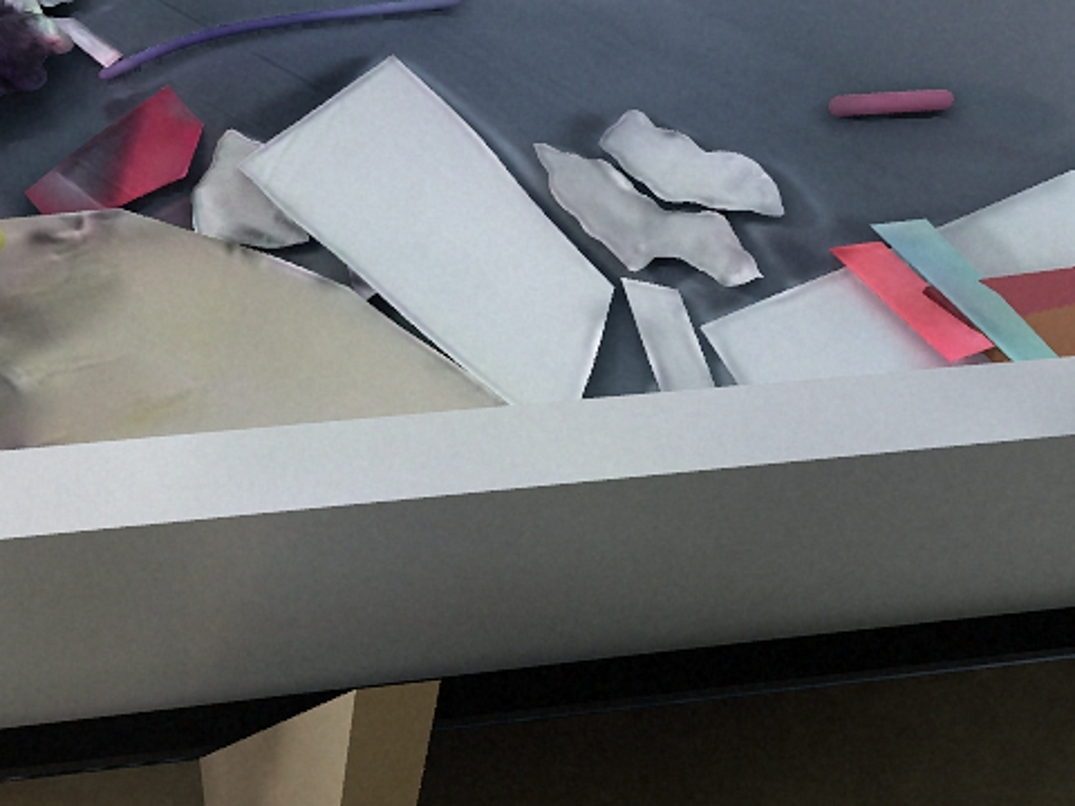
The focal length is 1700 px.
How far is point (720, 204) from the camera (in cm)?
81.3
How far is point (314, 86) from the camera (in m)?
0.821
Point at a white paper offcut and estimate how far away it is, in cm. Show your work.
Pixel: (424, 180)
Endpoints: (313, 110), (592, 367)
Apparent span = √((592 - 313)² + (367 - 110)²) = 379 px
True span ≈ 18.2 cm
Distance = focal length · true span / apparent span = 1700 · 18.2 / 379 = 81.6 cm
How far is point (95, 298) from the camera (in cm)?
72.9
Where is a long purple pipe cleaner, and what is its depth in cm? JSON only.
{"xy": [312, 16], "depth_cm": 83.4}
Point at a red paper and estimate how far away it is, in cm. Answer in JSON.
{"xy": [86, 180], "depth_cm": 77.4}
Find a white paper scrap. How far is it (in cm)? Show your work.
Pixel: (677, 166)
Endpoints: (602, 134), (783, 211)
Apparent span = √((783 - 602)² + (211 - 134)²) = 197 px
True span ≈ 9.4 cm
Distance = focal length · true span / apparent span = 1700 · 9.4 / 197 = 81.1 cm
